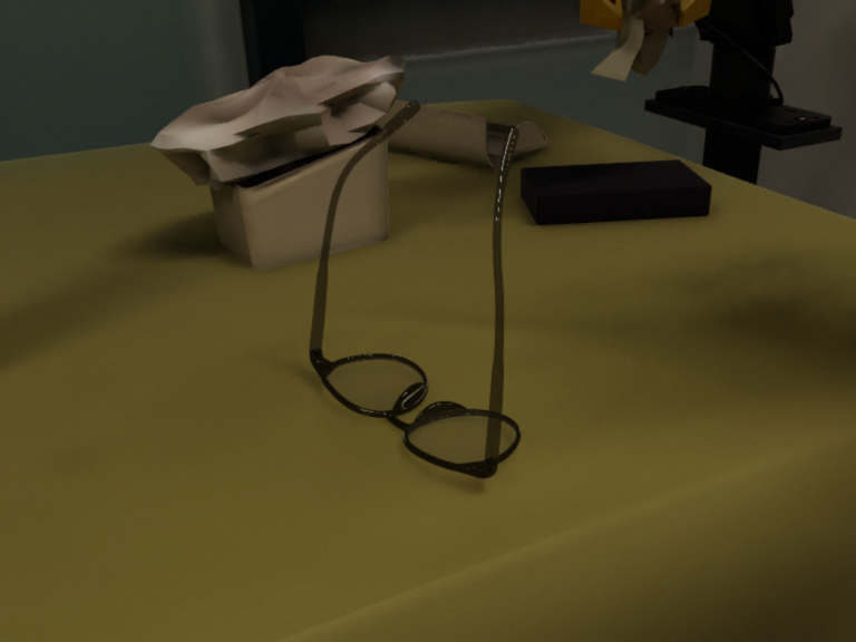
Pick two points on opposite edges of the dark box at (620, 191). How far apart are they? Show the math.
Real span ≈ 15.1 cm
Endpoints: (521, 197), (712, 187)
Apparent span = √((712 - 521)² + (197 - 187)²) = 191 px
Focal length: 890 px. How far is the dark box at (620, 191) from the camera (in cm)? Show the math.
Distance from the camera = focal length · real span / apparent span = 890 · 15.1 / 191 = 70.4 cm
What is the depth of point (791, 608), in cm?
43.6
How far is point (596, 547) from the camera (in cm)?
37.7
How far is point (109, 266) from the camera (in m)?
0.660
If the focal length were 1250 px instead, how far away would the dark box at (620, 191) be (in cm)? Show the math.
Distance from the camera = focal length · real span / apparent span = 1250 · 15.1 / 191 = 98.8 cm
